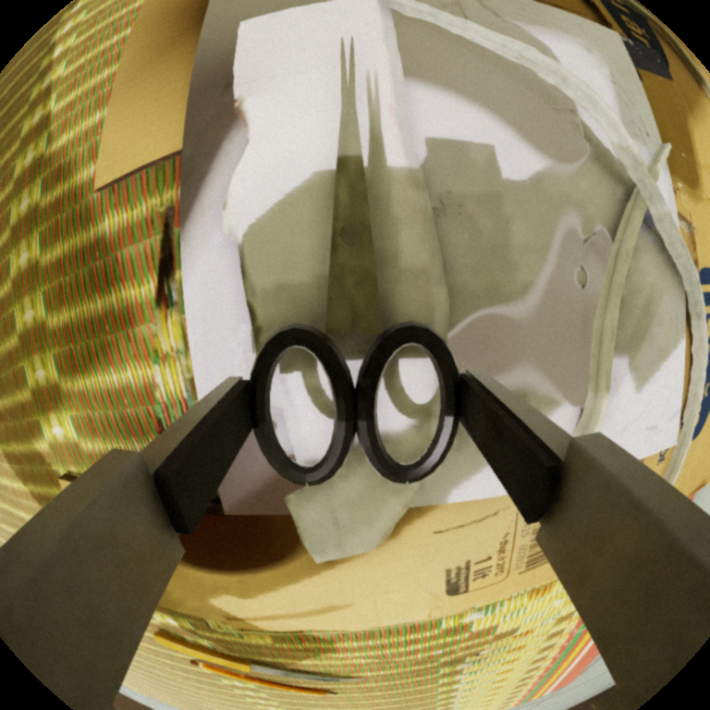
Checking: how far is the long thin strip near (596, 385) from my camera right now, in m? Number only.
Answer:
0.102
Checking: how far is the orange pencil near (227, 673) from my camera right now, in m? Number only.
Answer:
0.181
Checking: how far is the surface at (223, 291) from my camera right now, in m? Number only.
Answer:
0.109
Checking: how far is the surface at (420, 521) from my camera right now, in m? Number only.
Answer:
0.127
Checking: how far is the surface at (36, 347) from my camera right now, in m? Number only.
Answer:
0.121
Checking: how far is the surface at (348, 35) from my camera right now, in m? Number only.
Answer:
0.080
